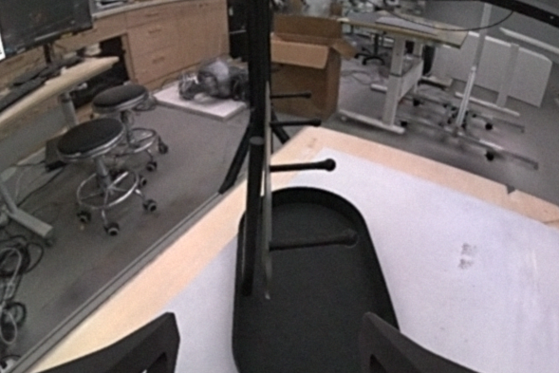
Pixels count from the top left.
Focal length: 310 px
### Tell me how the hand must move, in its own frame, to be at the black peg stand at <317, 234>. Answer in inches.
Shift 2.2 inches right, 4.0 inches down and 10.8 inches forward.

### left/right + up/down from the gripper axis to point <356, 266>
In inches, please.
To center point <356, 266> on the tool axis, the gripper moves 3.9 inches right and 4.6 inches down.

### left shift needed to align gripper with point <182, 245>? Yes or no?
yes

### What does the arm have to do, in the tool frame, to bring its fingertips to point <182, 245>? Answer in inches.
The TCP reaches point <182, 245> after a tool-frame translation of 4.9 inches left, 5.0 inches down and 11.4 inches forward.

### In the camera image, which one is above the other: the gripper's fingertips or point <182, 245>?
In the camera image, point <182, 245> is above the gripper's fingertips.

